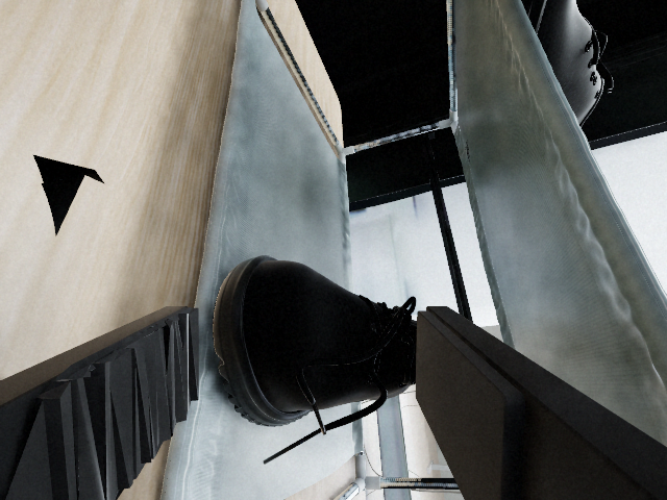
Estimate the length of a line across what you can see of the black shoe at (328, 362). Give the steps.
True size ≈ 9.4 cm
Endpoints: (280, 260), (356, 420)
Size in pixels = √((356 - 280)² + (420 - 260)²) = 177 px
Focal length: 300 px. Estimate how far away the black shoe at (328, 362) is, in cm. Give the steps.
Distance from the camera = focal length × true size / size in pixels = 300 × 9.4 / 177 = 15.9 cm
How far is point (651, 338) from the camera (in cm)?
9.5
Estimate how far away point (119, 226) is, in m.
0.136
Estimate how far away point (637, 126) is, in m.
1.104
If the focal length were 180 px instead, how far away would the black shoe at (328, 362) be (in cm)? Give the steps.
Distance from the camera = focal length × true size / size in pixels = 180 × 9.4 / 177 = 9.6 cm
